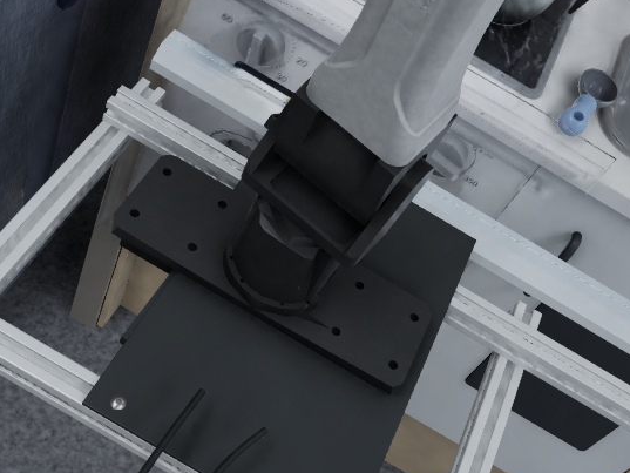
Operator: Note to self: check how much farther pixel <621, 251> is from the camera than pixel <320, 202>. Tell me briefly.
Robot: From the camera, pixel <621, 251> is more distant than pixel <320, 202> by 0.282 metres.
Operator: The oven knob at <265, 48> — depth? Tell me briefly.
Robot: From the viewpoint of this photo, the oven knob at <265, 48> is 0.814 metres away.
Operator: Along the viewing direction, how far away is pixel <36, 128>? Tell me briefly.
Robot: Pixel <36, 128> is at a depth of 1.008 metres.
